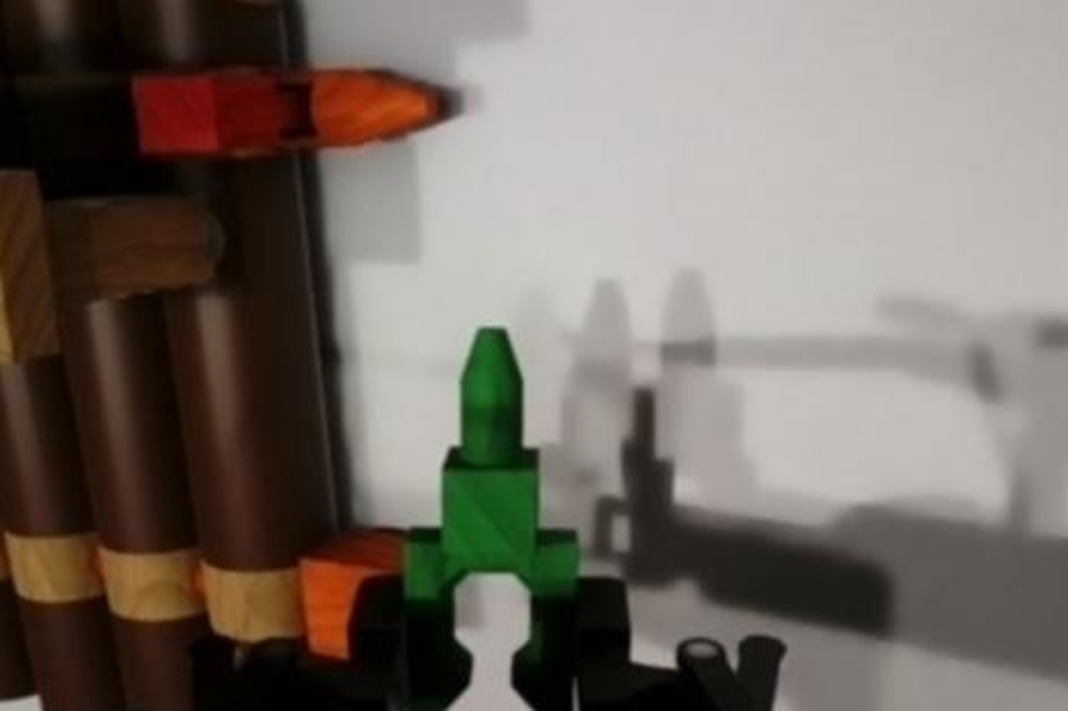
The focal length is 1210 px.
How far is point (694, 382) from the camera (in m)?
0.228
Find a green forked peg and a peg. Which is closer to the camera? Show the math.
Green forked peg: at (476, 488), depth ≈ 18.7 cm
Peg: at (362, 108), depth ≈ 21.9 cm
Depths: 18.7 < 21.9
Closer to the camera: green forked peg
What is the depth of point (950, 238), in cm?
20.1
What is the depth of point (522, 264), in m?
0.235
